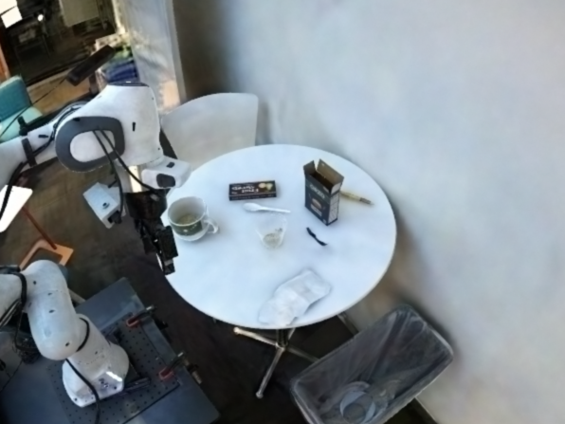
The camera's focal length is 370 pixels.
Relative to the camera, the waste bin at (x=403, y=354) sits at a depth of 1.356 m.
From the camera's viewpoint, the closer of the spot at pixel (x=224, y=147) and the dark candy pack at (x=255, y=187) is the dark candy pack at (x=255, y=187).
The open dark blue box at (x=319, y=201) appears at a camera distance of 1.099 m.
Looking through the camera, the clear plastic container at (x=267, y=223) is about 1.092 m away.
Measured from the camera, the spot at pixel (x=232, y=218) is 1.163 m away.
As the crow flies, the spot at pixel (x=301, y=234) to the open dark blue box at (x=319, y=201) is 0.112 m.
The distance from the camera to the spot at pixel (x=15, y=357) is 0.981 m.
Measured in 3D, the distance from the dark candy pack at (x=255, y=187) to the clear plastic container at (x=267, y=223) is 0.186 m.
